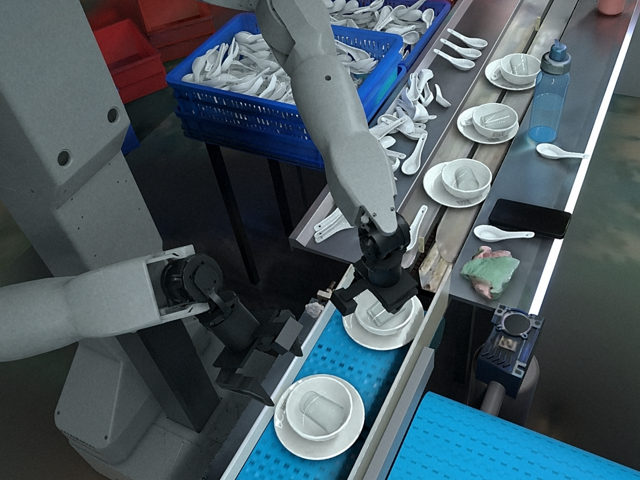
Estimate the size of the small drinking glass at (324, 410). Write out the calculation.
True span ≈ 7.8 cm
Opposite edges: (304, 395), (340, 423)
Span in pixels = √((340 - 304)² + (423 - 395)²) = 46 px
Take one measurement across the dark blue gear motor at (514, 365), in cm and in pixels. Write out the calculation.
True span ≈ 12.3 cm
Opposite edges: (474, 354), (539, 373)
Span in pixels = √((539 - 474)² + (373 - 354)²) = 68 px
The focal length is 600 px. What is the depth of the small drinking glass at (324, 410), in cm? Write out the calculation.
Distance = focal length × true span / span in pixels = 600 × 7.8 / 46 = 101.7 cm
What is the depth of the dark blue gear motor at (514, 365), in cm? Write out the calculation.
Distance = focal length × true span / span in pixels = 600 × 12.3 / 68 = 108.5 cm
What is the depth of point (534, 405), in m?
1.920
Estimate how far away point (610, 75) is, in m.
1.637
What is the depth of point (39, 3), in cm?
83.9
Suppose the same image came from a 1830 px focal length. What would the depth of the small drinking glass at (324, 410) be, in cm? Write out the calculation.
Distance = focal length × true span / span in pixels = 1830 × 7.8 / 46 = 310.3 cm
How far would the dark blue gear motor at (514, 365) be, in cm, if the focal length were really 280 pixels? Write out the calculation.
Distance = focal length × true span / span in pixels = 280 × 12.3 / 68 = 50.6 cm
